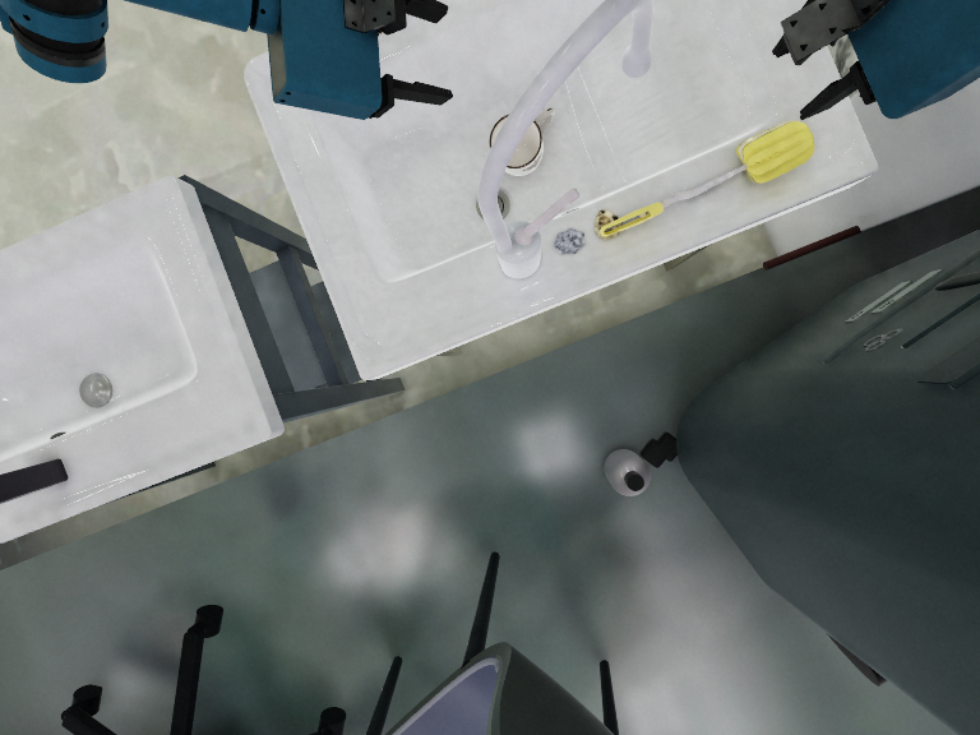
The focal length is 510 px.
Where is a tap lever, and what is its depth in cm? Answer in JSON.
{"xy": [526, 235], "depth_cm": 56.0}
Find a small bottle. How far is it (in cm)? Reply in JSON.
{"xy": [616, 474], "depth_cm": 105.1}
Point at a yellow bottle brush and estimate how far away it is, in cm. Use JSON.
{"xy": [794, 149], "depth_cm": 61.4}
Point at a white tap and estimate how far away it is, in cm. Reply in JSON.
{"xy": [518, 267], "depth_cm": 60.4}
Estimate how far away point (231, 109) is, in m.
1.528
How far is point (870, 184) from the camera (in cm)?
98.2
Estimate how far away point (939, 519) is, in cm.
40.3
